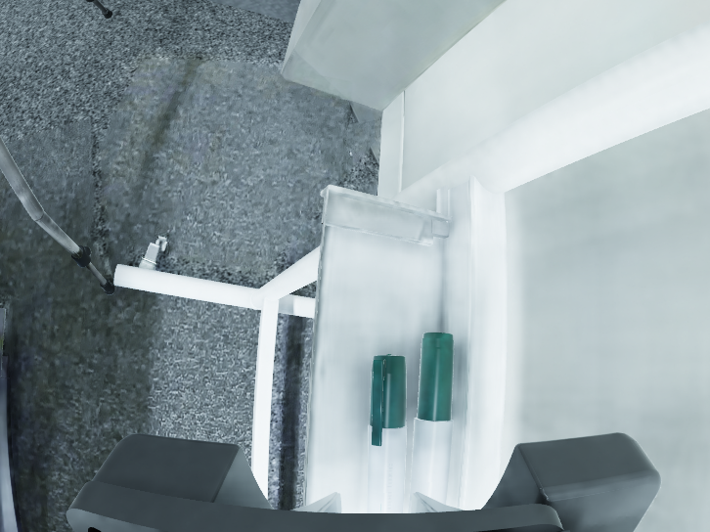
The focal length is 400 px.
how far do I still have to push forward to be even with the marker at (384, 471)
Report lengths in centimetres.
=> 1.9 centimeters
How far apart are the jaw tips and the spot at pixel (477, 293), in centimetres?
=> 10.7 centimeters
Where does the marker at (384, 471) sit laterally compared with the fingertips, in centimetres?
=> 0.4 centimeters to the right
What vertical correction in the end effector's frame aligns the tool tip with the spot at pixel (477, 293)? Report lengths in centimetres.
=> 6.0 centimeters up
